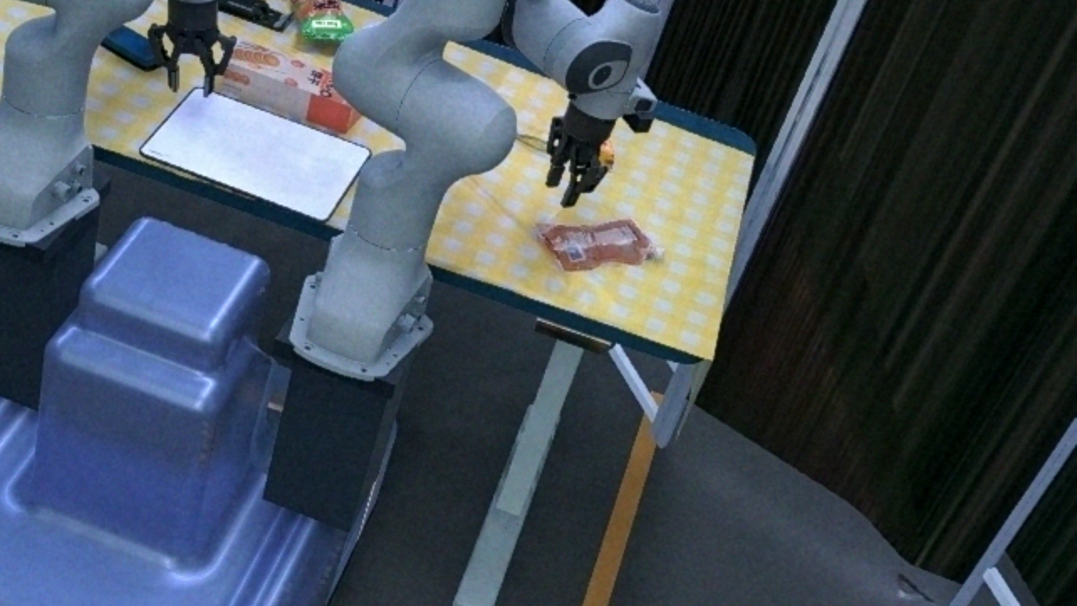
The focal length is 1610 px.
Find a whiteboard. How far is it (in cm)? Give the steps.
Pixel: (309, 173)
Opposite edges: (166, 119), (350, 187)
Span in the image = sqrt((350 - 166)^2 + (187 - 119)^2) = 196 px
Real span ≈ 30.3 cm
Depth = focal length * real span / span in the image = 1610 * 30.3 / 196 = 248.9 cm
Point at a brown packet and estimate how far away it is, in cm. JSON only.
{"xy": [569, 252], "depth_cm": 243.7}
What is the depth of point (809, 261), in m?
2.940
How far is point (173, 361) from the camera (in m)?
2.120
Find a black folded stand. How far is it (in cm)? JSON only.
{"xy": [255, 9], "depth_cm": 275.1}
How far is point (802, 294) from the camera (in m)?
2.977
